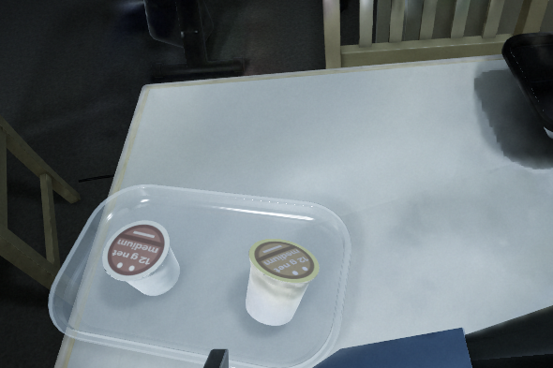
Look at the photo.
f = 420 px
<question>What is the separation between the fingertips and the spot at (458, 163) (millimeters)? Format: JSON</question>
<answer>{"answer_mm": 278}</answer>
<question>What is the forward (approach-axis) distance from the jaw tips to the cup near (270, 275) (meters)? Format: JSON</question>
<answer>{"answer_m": 0.103}</answer>
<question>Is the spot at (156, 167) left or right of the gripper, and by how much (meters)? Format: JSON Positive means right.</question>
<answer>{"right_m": -0.146}</answer>
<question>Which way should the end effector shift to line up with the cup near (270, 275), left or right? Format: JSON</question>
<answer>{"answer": "left"}</answer>
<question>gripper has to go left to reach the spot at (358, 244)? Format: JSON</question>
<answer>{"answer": false}</answer>
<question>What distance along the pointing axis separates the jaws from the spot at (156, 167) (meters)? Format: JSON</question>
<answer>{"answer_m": 0.260}</answer>
